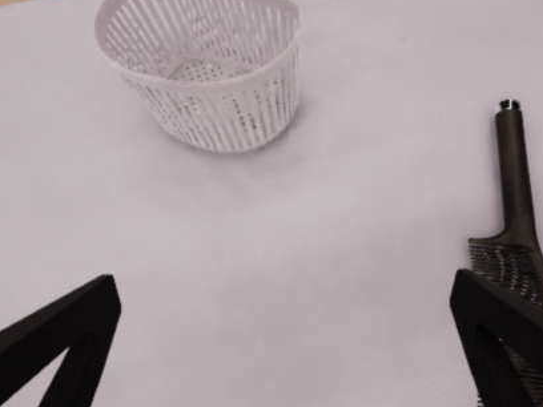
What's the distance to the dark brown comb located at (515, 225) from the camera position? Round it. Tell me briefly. Looking through the camera, the dark brown comb located at (515, 225) is about 0.24 metres away.
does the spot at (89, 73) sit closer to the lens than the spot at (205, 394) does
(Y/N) N
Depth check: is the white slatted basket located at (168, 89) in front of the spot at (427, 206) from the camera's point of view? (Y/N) Y
